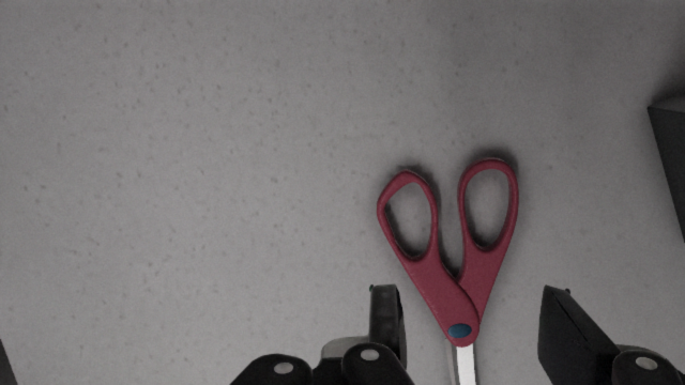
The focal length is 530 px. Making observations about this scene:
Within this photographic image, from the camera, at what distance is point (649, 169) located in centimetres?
25.8

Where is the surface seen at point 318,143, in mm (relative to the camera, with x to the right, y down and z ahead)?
(-12, -24, 263)

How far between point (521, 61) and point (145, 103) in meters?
0.183

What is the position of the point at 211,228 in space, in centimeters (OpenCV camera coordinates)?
(-6.8, 1.9, 27.6)

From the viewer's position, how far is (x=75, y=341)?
0.297 m

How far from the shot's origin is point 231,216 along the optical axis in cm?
27.4

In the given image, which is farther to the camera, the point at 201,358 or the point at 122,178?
the point at 201,358

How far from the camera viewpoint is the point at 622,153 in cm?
25.6

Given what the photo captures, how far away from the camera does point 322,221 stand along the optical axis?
0.272 meters

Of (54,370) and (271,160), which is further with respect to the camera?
(54,370)

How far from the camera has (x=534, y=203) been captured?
264 mm

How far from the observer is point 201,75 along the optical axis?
258 millimetres

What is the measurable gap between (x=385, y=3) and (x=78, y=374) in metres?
0.262

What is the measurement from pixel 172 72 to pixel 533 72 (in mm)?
173

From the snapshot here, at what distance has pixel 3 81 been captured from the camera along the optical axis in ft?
0.864

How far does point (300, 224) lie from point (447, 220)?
75 millimetres

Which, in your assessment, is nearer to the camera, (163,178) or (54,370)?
(163,178)
